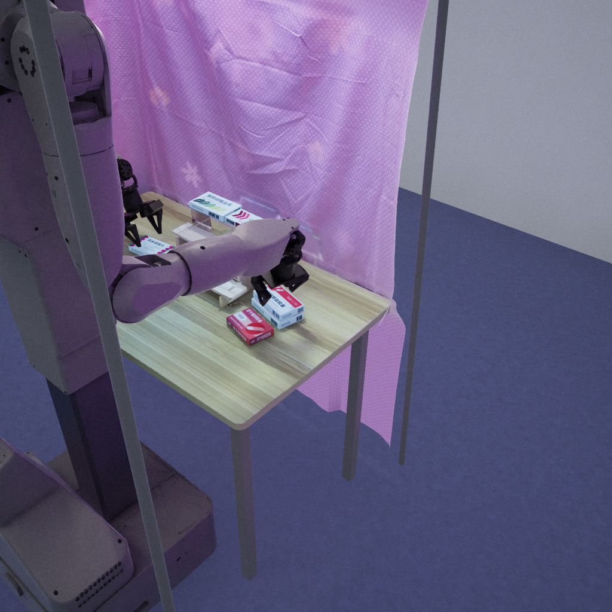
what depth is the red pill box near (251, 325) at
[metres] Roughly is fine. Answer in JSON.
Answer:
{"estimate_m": 1.7}
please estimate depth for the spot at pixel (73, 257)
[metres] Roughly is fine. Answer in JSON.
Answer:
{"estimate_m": 1.2}
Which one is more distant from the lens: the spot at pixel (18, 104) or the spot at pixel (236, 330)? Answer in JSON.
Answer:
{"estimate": "spot at pixel (236, 330)"}
